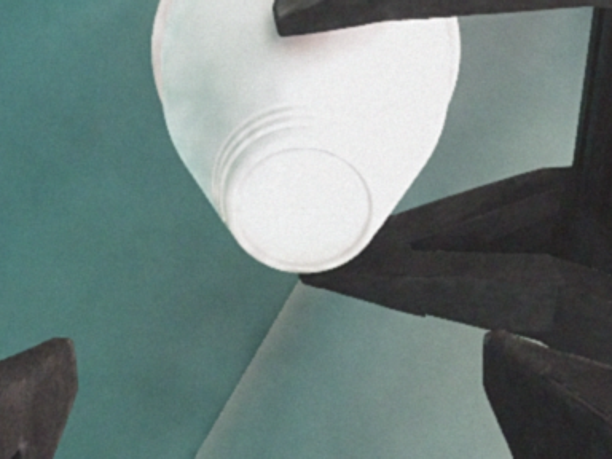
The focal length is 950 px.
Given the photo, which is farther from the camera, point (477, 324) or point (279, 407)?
point (279, 407)

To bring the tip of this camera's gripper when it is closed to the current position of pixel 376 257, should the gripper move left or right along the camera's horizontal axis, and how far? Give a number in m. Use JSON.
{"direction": "right", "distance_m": 0.021}

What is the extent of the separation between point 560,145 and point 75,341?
0.837 ft

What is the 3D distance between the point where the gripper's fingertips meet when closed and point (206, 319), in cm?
20.5

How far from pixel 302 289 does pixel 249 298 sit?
0.022m

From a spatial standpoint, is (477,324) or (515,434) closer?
(515,434)

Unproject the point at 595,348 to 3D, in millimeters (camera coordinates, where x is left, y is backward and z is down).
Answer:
(-66, -220, 27)

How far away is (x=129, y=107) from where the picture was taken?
408 millimetres

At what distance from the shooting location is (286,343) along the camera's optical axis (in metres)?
0.365

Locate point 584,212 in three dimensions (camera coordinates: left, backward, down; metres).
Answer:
(-0.069, -0.239, -0.004)

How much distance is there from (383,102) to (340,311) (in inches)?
7.90

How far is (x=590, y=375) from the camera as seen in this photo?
130 millimetres

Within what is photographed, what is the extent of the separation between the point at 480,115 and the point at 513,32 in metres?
0.068

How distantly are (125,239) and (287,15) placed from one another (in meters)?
0.206

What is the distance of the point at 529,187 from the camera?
24.7cm

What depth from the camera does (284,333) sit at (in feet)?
1.204

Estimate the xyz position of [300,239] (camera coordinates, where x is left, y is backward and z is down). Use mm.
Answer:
(1, -185, 2)

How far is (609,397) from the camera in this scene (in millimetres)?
120

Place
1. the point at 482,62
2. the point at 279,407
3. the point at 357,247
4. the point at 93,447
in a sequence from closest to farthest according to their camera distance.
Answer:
the point at 357,247 → the point at 93,447 → the point at 279,407 → the point at 482,62

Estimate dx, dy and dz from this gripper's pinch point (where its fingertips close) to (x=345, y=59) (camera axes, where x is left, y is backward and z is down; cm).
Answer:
(-1.3, -2.8, -5.1)

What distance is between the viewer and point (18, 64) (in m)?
0.404

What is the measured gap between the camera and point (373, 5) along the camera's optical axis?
0.594 feet

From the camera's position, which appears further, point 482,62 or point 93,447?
point 482,62

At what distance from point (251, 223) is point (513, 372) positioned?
6.2 cm

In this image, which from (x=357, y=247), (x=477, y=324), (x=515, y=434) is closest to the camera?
(x=515, y=434)

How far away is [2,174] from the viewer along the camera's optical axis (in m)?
0.373

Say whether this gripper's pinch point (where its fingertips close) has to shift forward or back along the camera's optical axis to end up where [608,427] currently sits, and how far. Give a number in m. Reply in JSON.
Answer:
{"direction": "back", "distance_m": 0.050}
